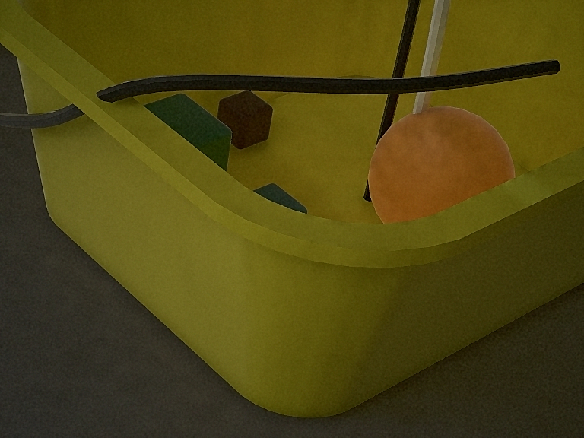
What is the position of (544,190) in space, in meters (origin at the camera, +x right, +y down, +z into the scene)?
(0.124, -0.014, 0.707)

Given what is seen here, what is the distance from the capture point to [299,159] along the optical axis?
3.151 feet

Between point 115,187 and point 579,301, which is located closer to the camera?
point 115,187

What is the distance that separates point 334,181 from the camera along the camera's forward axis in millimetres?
946

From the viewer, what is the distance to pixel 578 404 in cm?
81.2

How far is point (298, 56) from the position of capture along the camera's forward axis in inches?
40.06

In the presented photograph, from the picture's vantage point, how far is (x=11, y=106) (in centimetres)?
97.0

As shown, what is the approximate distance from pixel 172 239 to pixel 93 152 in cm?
7.0

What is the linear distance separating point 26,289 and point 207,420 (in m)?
0.14

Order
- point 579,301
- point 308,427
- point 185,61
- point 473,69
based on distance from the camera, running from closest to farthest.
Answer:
point 308,427, point 579,301, point 185,61, point 473,69

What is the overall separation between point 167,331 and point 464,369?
0.17m

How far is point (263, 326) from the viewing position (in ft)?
2.38

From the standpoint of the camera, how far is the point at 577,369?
837mm

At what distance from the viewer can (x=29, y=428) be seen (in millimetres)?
737

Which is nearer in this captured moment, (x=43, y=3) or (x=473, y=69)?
(x=43, y=3)

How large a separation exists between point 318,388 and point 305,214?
0.13 m

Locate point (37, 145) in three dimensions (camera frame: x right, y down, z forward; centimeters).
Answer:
(-14.8, -4.3, 84.0)
